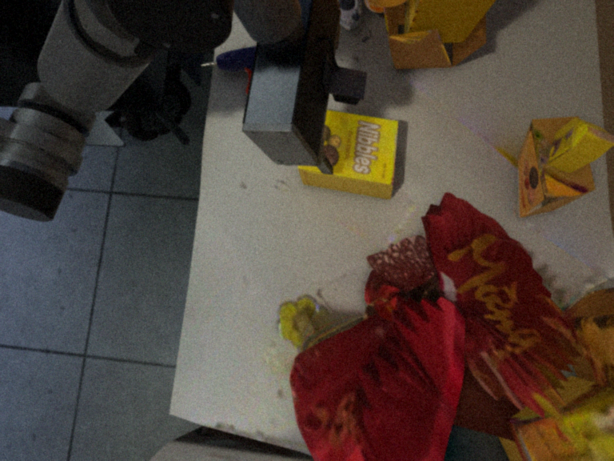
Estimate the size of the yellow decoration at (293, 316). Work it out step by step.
Actual span ≈ 5.4 cm
Edges: (285, 336), (302, 298)
Apparent span = √((302 - 285)² + (336 - 298)²) = 42 px
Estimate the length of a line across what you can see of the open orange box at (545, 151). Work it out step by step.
Actual span ≈ 11.7 cm
Edges: (538, 119), (558, 208)
Apparent span = √((558 - 538)² + (208 - 119)²) = 91 px
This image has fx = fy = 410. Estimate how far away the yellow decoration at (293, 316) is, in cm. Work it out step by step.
Depth = focal length · actual span / apparent span = 410 · 5.4 / 42 = 52.7 cm
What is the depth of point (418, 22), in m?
0.463
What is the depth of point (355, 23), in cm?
61.3
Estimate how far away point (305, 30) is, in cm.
32.1
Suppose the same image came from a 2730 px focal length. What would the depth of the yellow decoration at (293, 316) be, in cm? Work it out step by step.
Depth = focal length · actual span / apparent span = 2730 · 5.4 / 42 = 351.0 cm
